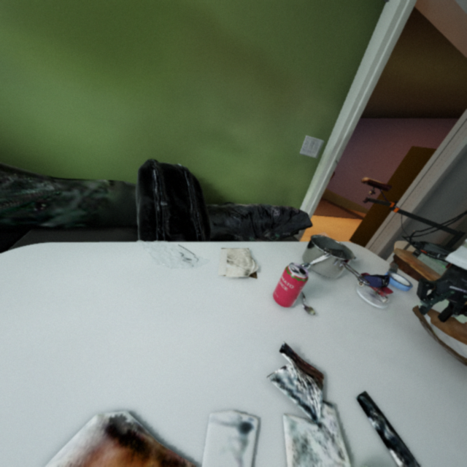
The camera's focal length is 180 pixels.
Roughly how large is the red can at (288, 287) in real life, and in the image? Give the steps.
Actual size ≈ 13.0 cm
Edges: (280, 305), (301, 264)
Size in the image = √((301 - 280)² + (305 - 264)²) = 46 px
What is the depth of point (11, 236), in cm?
80.2
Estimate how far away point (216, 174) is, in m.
1.161
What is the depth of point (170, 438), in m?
0.250
